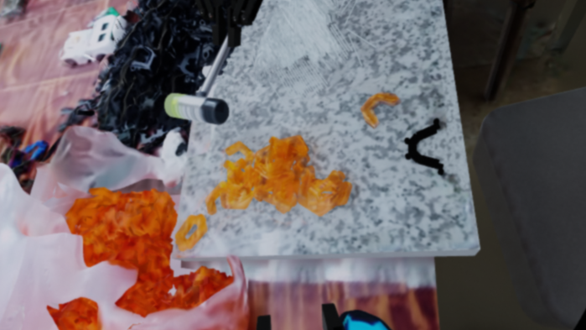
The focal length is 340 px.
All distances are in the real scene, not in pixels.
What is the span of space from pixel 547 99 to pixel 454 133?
0.619 meters

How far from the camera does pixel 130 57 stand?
48.7 centimetres

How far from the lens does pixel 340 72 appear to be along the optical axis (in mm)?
384

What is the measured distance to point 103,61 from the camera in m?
0.535

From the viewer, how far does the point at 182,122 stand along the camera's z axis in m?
0.462

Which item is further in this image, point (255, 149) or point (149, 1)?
point (149, 1)

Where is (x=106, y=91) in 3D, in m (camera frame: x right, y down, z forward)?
(-0.293, -0.116, 0.540)

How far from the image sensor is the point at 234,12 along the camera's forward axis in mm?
338

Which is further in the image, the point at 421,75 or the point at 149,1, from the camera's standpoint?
the point at 149,1

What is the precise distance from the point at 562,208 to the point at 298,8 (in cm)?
64.1

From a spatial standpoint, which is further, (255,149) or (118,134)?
(118,134)

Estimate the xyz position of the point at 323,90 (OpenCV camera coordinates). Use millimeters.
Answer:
(34, -84, 384)

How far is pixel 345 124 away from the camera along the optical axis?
1.170 ft

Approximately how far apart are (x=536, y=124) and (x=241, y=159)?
0.698 metres

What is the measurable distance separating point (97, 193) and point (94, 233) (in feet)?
0.221

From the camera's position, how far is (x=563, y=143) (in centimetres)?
70.8

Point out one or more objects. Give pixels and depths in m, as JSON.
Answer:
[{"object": "speckled slab", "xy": [409, 209], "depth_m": 0.301}, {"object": "stool", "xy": [496, 85], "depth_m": 0.967}]

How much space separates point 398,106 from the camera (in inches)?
13.48
